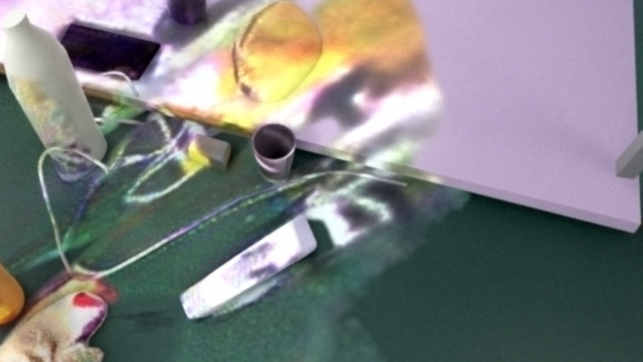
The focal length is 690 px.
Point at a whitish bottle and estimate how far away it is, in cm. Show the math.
Location: (36, 85)
Edge pixels: (19, 102), (76, 76)
Span in the image = sqrt((76 - 19)^2 + (102 - 76)^2) = 63 px
Physical span: about 7.8 cm
Depth = focal length * physical span / span in the image = 690 * 7.8 / 63 = 85.4 cm
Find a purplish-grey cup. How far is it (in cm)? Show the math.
Location: (275, 145)
Edge pixels: (255, 152), (293, 152)
Span in the image = 293 - 255 = 38 px
Physical span: about 5.1 cm
Depth = focal length * physical span / span in the image = 690 * 5.1 / 38 = 92.6 cm
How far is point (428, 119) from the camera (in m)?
0.979
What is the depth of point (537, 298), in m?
0.893
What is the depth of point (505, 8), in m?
1.073
